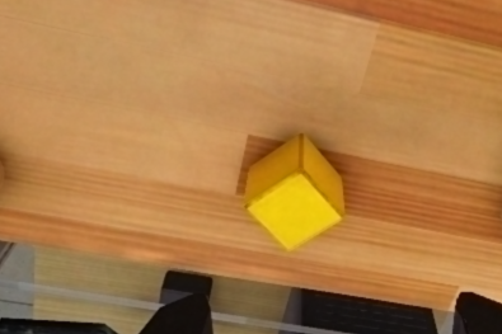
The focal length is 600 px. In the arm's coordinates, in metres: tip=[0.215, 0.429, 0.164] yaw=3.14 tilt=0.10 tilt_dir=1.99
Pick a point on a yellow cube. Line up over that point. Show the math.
Yellow cube: at (290, 189)
Going straight down, the gripper lands at: (322, 100)
Error right in the picture ~ -0.013 m
Error up in the picture ~ -0.024 m
Picture right, in the arm's axes = (cos(yaw), sin(yaw)) = (cos(3.14), sin(3.14)) = (-1.000, 0.002)
Picture up, in the arm's axes = (-sin(yaw), cos(yaw)) = (-0.002, -1.000)
Move = error right * picture right + error up * picture up = -0.013 * (-1.000, 0.002) + (-0.024) * (-0.002, -1.000) = (0.013, 0.024) m
Goal = tip + move = (0.215, 0.429) + (0.013, 0.024) = (0.228, 0.453) m
Length of the move = sqrt(0.013**2 + 0.024**2) = 0.027 m
Lined up before moving (within 0.02 m)? 0.027 >= 0.02, so no
